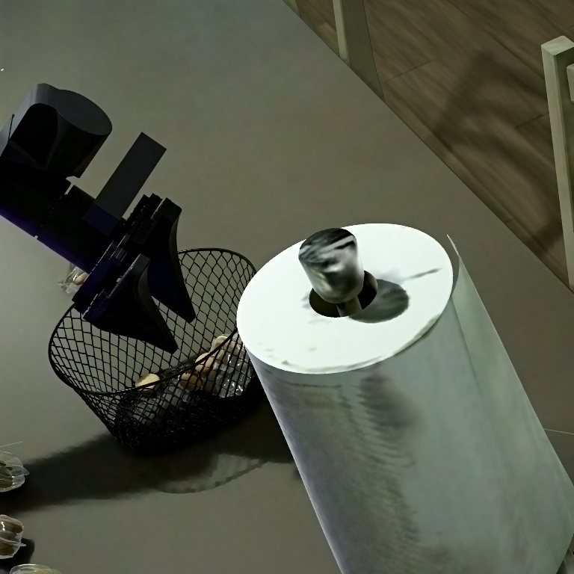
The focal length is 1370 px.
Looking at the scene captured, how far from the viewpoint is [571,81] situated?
1507 mm

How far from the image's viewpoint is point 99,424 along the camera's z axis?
4.271 feet

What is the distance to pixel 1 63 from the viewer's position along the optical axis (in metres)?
2.042

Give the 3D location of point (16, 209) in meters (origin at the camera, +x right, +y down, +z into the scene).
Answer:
(-0.226, -0.065, 1.147)

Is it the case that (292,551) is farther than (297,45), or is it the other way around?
(297,45)

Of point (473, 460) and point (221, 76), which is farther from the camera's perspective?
point (221, 76)

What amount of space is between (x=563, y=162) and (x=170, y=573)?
70.5 cm

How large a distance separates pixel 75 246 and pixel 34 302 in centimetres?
36.7

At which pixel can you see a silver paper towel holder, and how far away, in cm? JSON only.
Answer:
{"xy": [326, 250], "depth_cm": 80.3}

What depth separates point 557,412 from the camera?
1130 mm

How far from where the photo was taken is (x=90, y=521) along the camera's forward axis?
120.0 centimetres

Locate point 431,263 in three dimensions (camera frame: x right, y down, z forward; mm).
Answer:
(87, -14, 826)

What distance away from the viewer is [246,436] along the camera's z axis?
1.225 meters

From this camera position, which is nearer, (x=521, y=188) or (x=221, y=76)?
(x=221, y=76)

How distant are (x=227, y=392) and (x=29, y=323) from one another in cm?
34.9

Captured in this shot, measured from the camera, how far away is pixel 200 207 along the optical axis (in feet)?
5.093

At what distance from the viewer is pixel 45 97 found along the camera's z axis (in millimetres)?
1111

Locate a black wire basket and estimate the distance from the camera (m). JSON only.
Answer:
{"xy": [221, 419], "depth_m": 1.246}

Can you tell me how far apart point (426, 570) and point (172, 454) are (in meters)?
0.410
